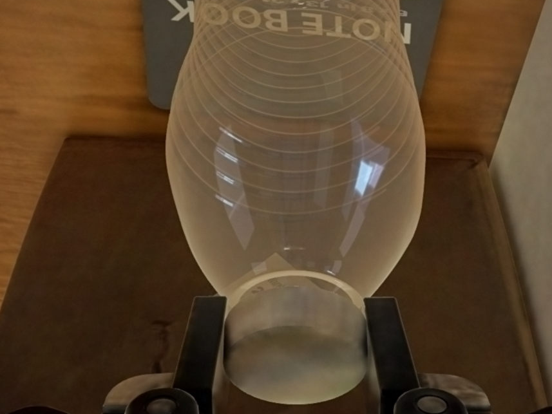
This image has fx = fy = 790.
please estimate depth for the surface at [493, 146]
Report lengths in centimeters. Use a full sentence.
Answer: The distance between the lens and the surface at [493, 146] is 40.6 centimeters.
If you measured from the camera, would the surface at [42, 409] or the surface at [229, 357] be closer? Use a full sentence.
Answer: Between the surface at [42, 409] and the surface at [229, 357], the one more in the foreground is the surface at [42, 409].
Could you estimate how far the surface at [165, 15] is from the camera (centimeters)? Use a full sentence.
Answer: From the lens, the surface at [165, 15] is about 34.8 centimeters away.
